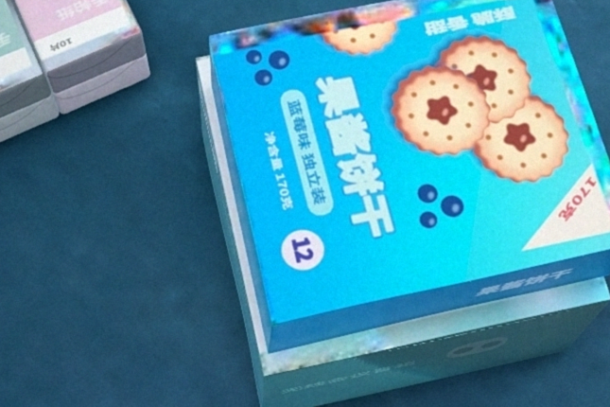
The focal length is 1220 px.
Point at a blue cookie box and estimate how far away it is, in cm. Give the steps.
Location: (306, 141)
Opposite edges: (233, 195), (594, 118)
Size in the image = sqrt((594 - 233)^2 + (195 - 118)^2) = 369 px
Physical size: about 16.4 cm
Distance from the camera = focal length * physical size / size in the image = 1220 * 16.4 / 369 = 54.2 cm
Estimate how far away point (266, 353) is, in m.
0.541
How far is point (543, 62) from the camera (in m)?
0.555
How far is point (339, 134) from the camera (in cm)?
53.5
